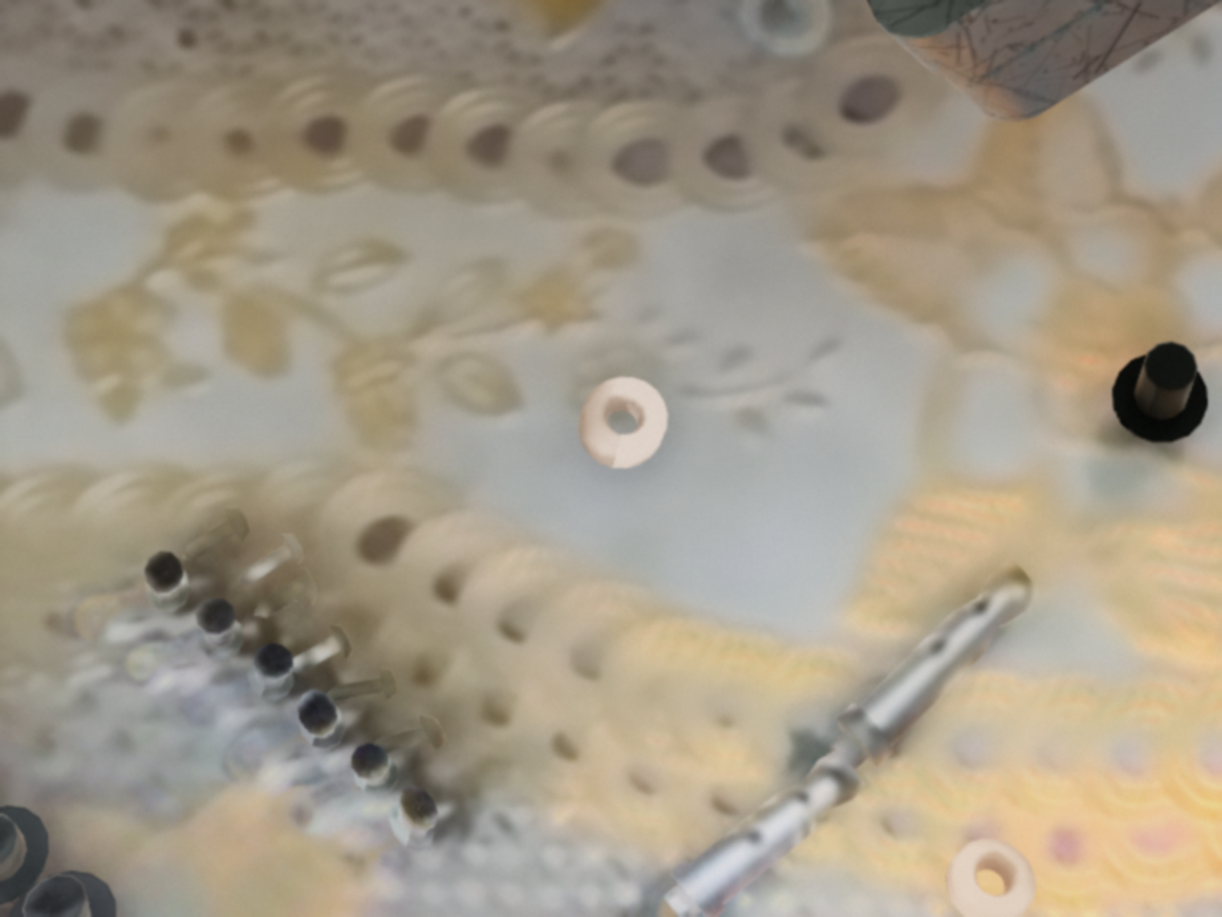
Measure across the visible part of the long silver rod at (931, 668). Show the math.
Physical size ≈ 3.8 cm
Opposite edges: (843, 757), (1026, 574)
Apparent size = √((1026 − 843)² + (757 − 574)²) = 259 px
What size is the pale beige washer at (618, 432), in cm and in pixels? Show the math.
Physical size ≈ 1.4 cm
Opposite edges: (608, 466), (637, 378)
Apparent size = √((637 − 608)² + (466 − 378)²) = 93 px
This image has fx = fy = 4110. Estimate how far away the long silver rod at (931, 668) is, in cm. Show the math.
Distance = focal length × physical size / apparent size = 4110 × 3.8 / 259 = 60.3 cm
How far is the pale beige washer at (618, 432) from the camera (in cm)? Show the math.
Distance = focal length × physical size / apparent size = 4110 × 1.4 / 93 = 61.9 cm
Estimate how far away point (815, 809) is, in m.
0.575
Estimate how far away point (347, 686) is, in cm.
58.5
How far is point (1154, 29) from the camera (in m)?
0.422
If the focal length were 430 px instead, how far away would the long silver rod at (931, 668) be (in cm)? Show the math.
Distance = focal length × physical size / apparent size = 430 × 3.8 / 259 = 6.3 cm
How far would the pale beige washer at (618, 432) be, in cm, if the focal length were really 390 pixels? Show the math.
Distance = focal length × physical size / apparent size = 390 × 1.4 / 93 = 5.9 cm
